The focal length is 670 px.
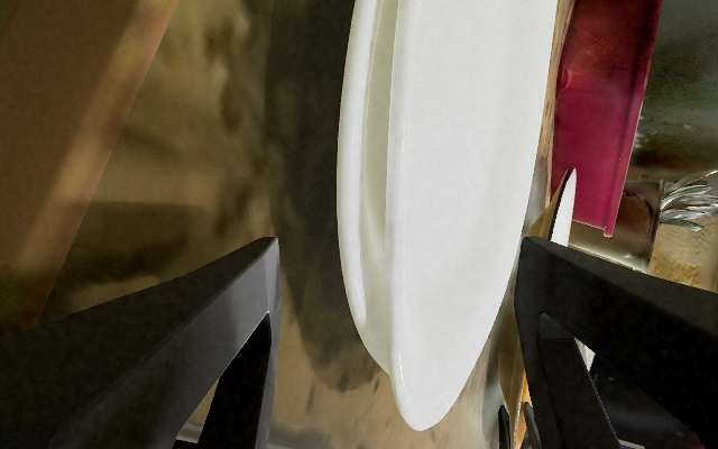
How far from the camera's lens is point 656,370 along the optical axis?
0.218 feet

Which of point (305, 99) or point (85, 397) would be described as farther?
point (305, 99)

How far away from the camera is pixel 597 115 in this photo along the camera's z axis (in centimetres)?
60.2

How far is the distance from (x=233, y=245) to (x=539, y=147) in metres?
0.479

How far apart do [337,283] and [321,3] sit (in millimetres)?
74

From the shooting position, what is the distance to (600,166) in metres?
0.662

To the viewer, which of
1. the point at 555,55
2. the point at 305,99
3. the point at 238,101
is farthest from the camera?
the point at 555,55

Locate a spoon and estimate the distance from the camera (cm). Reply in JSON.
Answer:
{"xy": [690, 177], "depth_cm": 78.8}

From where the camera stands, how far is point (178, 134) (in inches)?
4.16

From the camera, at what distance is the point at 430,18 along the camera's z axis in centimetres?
17.6

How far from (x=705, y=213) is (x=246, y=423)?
2.772 feet

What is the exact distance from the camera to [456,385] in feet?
0.756

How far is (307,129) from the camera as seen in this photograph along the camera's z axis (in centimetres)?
14.8

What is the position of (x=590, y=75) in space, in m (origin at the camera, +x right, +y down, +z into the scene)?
(0.199, -0.128, 0.575)

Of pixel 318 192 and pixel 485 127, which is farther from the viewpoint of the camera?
pixel 485 127

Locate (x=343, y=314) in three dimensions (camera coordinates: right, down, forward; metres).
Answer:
(-0.004, 0.026, 0.192)

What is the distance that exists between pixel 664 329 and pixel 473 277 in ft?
0.672

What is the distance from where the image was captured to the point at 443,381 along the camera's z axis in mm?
217

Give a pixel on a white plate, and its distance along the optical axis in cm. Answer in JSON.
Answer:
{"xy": [449, 135], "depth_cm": 21.5}
